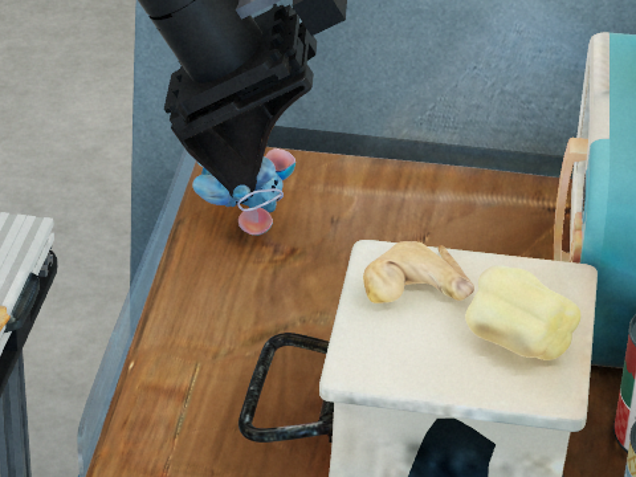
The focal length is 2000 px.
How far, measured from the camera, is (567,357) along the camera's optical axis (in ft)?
3.774

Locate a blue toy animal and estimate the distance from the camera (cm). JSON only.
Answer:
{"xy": [274, 172], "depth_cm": 138.3}

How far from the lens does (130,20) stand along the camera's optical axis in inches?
117.65

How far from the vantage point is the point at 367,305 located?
3.885 ft

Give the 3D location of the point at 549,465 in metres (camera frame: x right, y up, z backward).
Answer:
(0.131, -0.129, -1.138)

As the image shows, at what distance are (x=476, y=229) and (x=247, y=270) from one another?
17.1 centimetres

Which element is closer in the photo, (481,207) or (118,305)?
(481,207)

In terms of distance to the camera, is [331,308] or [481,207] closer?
[331,308]

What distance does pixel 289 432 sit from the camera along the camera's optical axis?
3.878ft

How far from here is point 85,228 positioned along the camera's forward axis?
8.364 feet

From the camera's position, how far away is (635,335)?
3.962 feet

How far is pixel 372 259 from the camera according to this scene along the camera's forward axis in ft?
4.010

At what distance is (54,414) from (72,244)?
1.074ft

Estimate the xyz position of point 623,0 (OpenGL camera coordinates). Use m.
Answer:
(0.225, 0.176, -1.478)

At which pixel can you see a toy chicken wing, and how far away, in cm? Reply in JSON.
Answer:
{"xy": [402, 270], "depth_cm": 117.9}

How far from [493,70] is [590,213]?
0.303 meters

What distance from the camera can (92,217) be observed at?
256.9 centimetres

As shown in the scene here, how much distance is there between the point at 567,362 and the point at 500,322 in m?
0.048

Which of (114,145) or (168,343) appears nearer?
(168,343)
